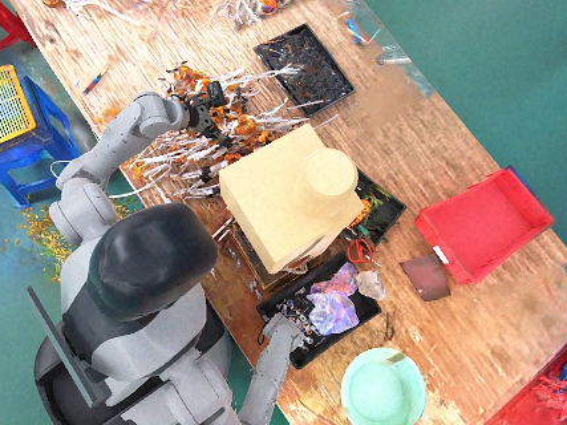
Input: Are the camera and the pale green basin located at (383,385) more than 1 meter apart? Return a boolean.
Output: True
Input: Range to the dark brown board located at (434,287)? Measure in m.
Output: 1.71 meters.
Input: Of the tan machine located at (278,197) and the blue stool located at (51,140), which one is farther from the camera?
Output: The blue stool.
Input: Give me the direct distance from the red crate located at (503,222) to the tan machine located at (278,197). Measure in m.
Output: 1.10 meters.
Input: If you measured from the camera, would the red crate located at (503,222) or the spot at pixel (187,303) be closer?
Output: The spot at pixel (187,303).
Input: If you measured straight from the pale green basin located at (383,385) to the dark brown board located at (434,287) with a ruler, what would you get? Measure in m.
Output: 0.39 meters.
